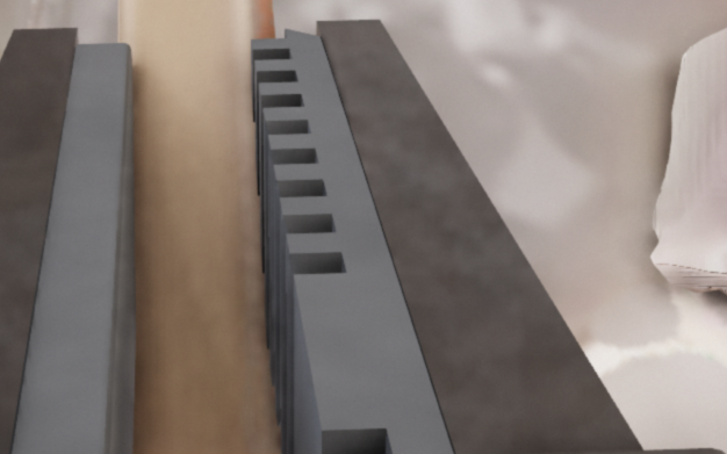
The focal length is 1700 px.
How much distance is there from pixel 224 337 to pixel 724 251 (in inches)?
2.94

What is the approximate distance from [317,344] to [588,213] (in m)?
0.103

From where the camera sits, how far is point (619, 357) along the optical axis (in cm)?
15.1

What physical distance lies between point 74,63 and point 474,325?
3.8 centimetres

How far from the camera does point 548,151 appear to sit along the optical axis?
16.2 cm

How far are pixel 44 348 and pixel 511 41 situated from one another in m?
0.115

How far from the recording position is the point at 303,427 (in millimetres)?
60

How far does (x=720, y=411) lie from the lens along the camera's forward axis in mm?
149

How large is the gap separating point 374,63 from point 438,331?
32mm

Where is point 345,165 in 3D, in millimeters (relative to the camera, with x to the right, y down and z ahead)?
(-1, -3, 75)

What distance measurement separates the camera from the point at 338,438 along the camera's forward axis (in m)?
0.053

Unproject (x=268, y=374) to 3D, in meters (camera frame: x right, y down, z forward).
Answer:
(-0.005, 0.007, 0.084)

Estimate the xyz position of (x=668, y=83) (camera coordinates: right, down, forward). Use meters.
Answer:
(0.029, -0.014, 0.167)

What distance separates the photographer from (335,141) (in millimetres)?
77

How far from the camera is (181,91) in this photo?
9.3cm

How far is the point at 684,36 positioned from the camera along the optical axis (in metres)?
0.169

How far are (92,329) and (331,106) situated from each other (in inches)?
1.02

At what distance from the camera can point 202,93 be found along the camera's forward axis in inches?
3.68
